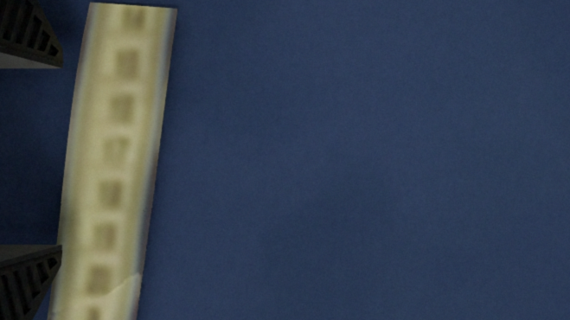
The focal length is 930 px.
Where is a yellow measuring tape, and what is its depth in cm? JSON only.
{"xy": [114, 176], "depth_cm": 21.4}
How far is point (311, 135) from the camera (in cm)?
21.6
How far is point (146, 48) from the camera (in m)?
0.21
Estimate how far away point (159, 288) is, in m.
0.22
